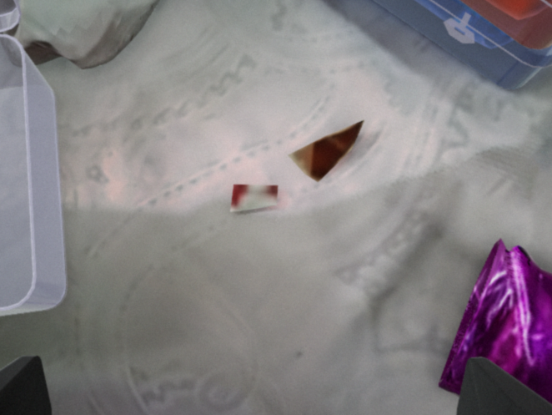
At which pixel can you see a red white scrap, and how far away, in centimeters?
(243, 193), 24.9 centimeters

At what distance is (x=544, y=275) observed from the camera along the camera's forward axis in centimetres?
22.2

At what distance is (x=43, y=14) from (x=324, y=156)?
0.383 feet

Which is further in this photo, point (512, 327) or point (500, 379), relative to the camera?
point (512, 327)

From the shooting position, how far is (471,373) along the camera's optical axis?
0.340 feet

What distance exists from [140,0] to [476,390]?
20.6 centimetres

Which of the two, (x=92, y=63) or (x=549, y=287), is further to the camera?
(x=92, y=63)

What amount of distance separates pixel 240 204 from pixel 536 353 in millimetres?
118

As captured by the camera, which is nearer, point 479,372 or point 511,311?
point 479,372

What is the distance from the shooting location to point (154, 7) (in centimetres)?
26.9

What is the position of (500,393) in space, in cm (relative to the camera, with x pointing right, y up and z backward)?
(3.2, -2.7, -9.1)

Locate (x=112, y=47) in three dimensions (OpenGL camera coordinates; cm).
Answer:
(-6.5, 6.4, -25.5)

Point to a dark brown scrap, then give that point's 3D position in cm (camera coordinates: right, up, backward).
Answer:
[307,158], at (1.2, 1.9, -25.2)

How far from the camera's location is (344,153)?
0.250m

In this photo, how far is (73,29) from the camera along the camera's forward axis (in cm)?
23.8

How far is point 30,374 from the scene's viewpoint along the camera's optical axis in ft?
0.326

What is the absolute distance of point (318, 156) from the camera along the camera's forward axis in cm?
25.2

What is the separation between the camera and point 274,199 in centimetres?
24.8
